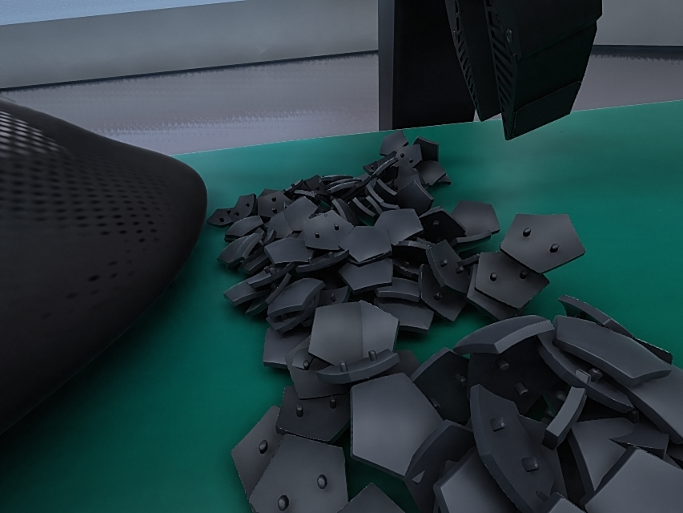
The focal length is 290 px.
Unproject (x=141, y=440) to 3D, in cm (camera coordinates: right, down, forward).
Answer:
(-5.0, 4.6, 7.2)

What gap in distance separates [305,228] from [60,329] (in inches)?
2.89

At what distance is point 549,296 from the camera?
0.320 feet

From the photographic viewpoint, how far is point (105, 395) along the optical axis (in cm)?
8.3

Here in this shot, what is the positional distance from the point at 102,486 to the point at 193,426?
0.065 feet

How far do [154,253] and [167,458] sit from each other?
56mm

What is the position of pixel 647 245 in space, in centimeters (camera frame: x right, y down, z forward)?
(12.1, -0.4, 11.4)

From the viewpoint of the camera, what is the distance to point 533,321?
57 millimetres

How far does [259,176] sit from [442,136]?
6.30 inches

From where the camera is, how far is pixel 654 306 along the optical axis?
91 millimetres

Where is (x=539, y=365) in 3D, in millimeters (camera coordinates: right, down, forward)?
(42, 23, 62)

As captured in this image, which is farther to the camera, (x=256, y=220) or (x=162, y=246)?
(x=256, y=220)

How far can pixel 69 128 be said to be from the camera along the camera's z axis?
12.4cm

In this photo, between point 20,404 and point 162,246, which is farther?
point 162,246

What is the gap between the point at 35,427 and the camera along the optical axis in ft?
0.255

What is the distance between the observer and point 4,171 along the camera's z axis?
0.084 meters

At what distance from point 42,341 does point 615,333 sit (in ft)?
0.402

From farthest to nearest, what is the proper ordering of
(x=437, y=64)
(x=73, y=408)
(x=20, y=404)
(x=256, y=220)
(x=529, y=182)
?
(x=437, y=64) → (x=529, y=182) → (x=256, y=220) → (x=73, y=408) → (x=20, y=404)

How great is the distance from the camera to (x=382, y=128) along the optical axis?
24.85 inches

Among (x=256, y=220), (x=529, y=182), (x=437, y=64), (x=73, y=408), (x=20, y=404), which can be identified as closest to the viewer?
(x=20, y=404)

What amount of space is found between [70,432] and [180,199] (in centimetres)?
8.1

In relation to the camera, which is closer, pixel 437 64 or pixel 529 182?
pixel 529 182

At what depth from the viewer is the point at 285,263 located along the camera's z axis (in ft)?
0.335
